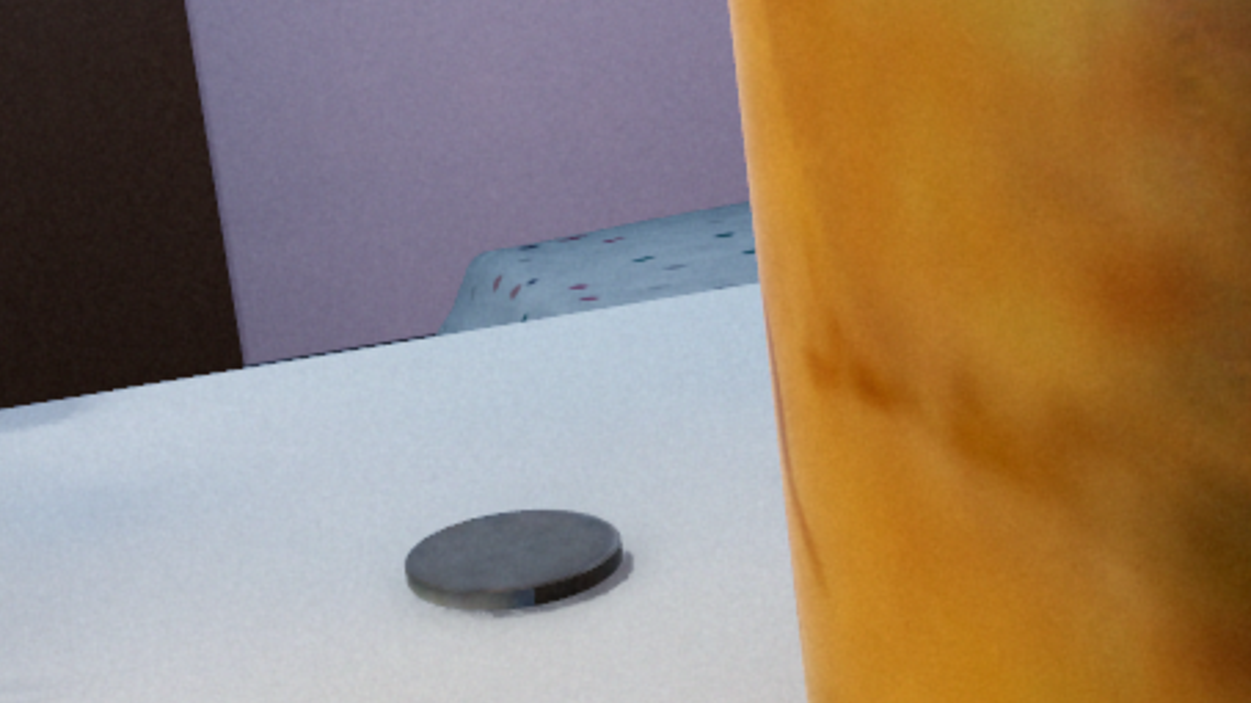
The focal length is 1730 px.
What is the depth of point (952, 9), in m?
0.16
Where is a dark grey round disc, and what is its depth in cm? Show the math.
Position in the image: (511, 580)
Edges: (405, 569), (622, 550)
Size in the image = √((622 - 405)² + (569 - 550)²) = 218 px
Real size ≈ 4.1 cm
Depth = focal length · real size / size in the image = 1730 · 4.1 / 218 = 32.5 cm
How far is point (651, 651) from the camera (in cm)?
28.6
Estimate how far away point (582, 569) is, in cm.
31.3
